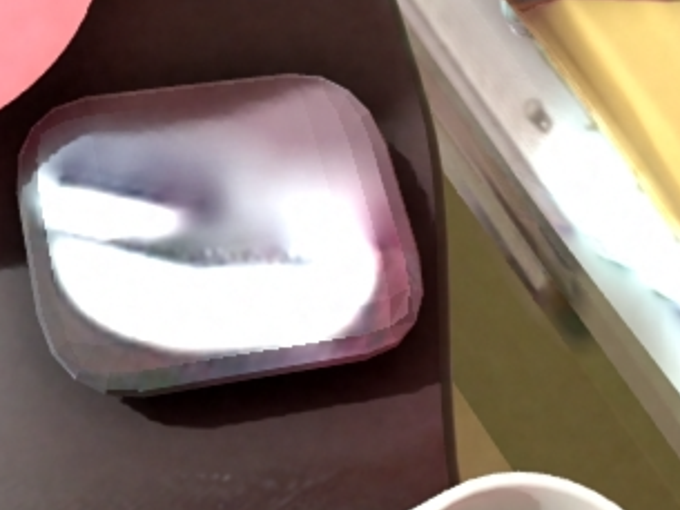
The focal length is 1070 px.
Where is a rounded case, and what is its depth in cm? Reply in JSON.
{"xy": [175, 217], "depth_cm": 16.7}
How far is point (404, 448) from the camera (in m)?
0.180
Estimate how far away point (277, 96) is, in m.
0.180
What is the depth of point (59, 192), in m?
0.167
